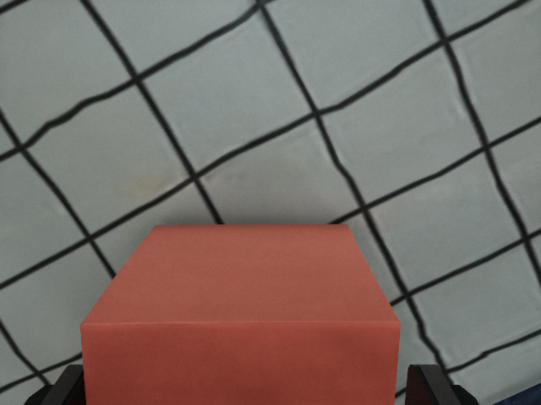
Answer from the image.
- the spot at pixel (x=175, y=320) range from camera (m): 0.098
- depth reading for the spot at pixel (x=272, y=274) (m): 0.121
- the spot at pixel (x=385, y=376) z-depth (m): 0.100
- camera range to the spot at pixel (x=340, y=235) (m): 0.150
- spatial distance the spot at pixel (x=144, y=380) to the spot at pixel (x=175, y=320) (m): 0.016
